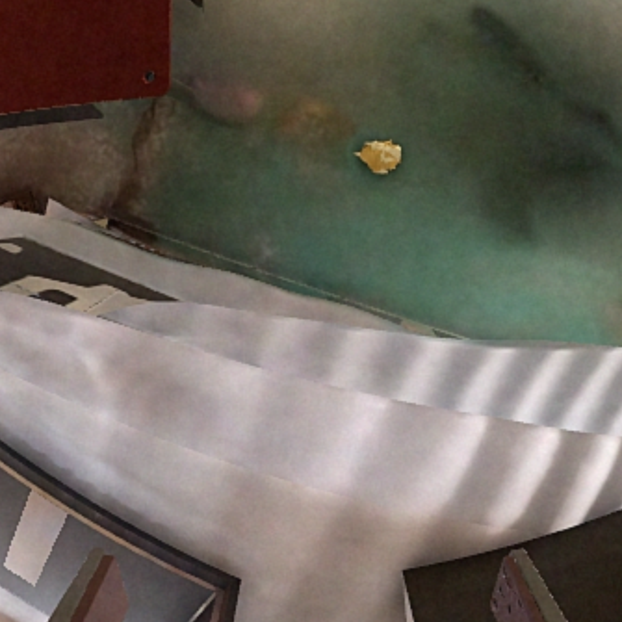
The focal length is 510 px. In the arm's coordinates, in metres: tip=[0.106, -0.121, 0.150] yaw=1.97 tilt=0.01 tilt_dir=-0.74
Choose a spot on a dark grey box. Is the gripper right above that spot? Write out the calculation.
Dark grey box: pixel (173, 608)
Where the gripper would land: (313, 382)
Error right in the image ≈ -0.085 m
Error up in the image ≈ -0.155 m
Image right, in the arm's axes = (cos(yaw), sin(yaw)) = (cos(1.97), sin(1.97)) = (-0.389, 0.921)
Image up, in the arm's axes = (-sin(yaw), cos(yaw)) = (-0.921, -0.389)
Move = error right × image right + error up × image up = -0.085 × (-0.389, 0.921) + (-0.155) × (-0.921, -0.389) = (0.176, -0.018) m
Goal = tip + move = (0.106, -0.121) + (0.176, -0.018) = (0.282, -0.139) m
Length of the move = √(0.176² + (-0.018)²) = 0.177 m
Lined up (within 0.02 m)? 0.177 ≥ 0.02, so no
